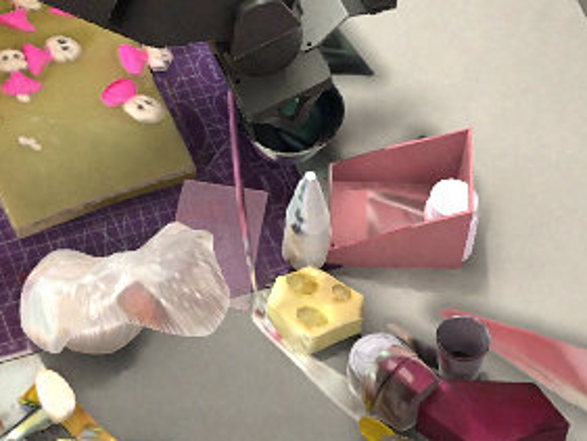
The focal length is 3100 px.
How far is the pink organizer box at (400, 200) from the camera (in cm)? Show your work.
Physical span: about 8.9 cm
Opposite edges: (400, 144), (400, 267)
Apparent span = 267 - 144 = 123 px
Depth = focal length * physical span / apparent span = 3100 * 8.9 / 123 = 224.3 cm
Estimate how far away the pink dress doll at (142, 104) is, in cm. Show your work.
Physical span: about 4.8 cm
Opposite edges: (106, 87), (164, 114)
Apparent span = sqrt((164 - 106)^2 + (114 - 87)^2) = 64 px
Depth = focal length * physical span / apparent span = 3100 * 4.8 / 64 = 232.5 cm
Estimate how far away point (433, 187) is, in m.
2.269
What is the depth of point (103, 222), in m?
2.238
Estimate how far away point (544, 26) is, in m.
2.374
